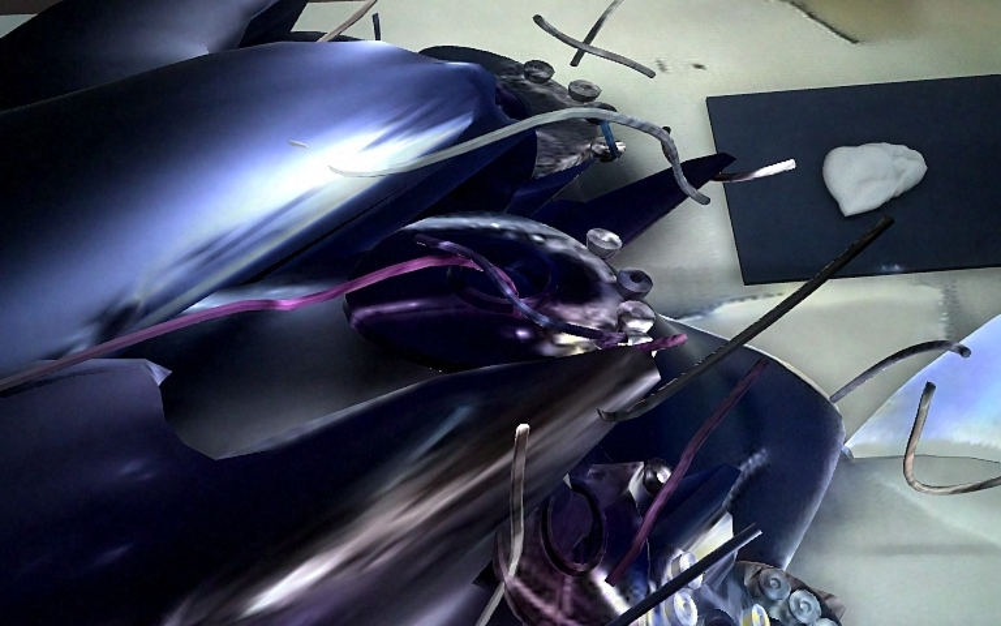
[INFO] the crumpled cloth at column 883, row 178 grip opening (mm): 27
[INFO] max dimension of the crumpled cloth at column 883, row 178 (mm): 43
